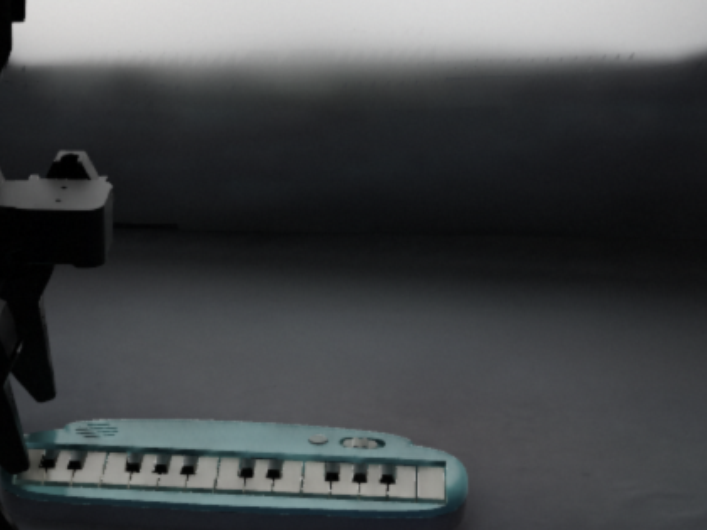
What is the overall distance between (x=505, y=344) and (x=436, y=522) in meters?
0.27

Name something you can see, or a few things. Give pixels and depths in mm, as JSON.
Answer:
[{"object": "light blue toy keyboard", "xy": [260, 487], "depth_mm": 1222}]

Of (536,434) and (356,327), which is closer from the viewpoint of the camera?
(536,434)

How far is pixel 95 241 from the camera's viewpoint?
1182 millimetres

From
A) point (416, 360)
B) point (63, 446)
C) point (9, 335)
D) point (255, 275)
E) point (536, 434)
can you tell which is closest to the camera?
point (9, 335)

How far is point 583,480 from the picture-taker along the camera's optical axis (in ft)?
4.25

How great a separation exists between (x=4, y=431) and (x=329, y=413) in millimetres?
242

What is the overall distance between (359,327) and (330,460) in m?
0.24

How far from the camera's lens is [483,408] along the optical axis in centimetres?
137.9

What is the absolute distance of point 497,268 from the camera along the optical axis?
1.59 m

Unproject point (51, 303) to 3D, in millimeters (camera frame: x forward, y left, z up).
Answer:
(1506, 193, -25)

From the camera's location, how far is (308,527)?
1.21m

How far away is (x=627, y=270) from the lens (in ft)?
5.24

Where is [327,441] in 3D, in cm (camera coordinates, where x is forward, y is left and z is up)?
(126.7, 1.4, -9.4)

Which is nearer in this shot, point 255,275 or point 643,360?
point 643,360

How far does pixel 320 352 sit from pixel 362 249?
0.599 feet

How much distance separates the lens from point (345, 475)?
1238 millimetres

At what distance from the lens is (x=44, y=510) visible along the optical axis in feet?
3.99
